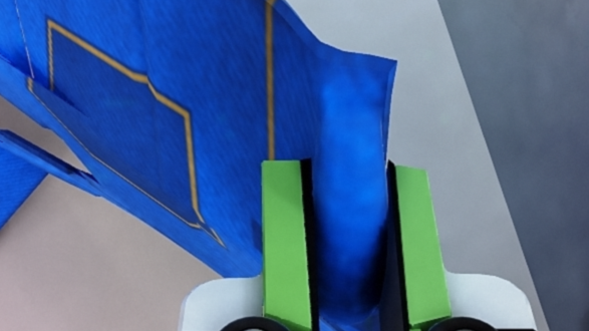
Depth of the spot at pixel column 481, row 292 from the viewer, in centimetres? around 13.1 cm
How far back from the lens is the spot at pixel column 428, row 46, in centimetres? around 185.9 cm
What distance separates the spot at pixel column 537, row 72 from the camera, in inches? around 78.2 in
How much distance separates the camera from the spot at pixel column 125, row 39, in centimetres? around 22.3 cm
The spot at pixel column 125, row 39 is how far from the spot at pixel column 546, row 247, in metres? around 1.926 m
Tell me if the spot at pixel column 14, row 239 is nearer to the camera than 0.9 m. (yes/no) yes
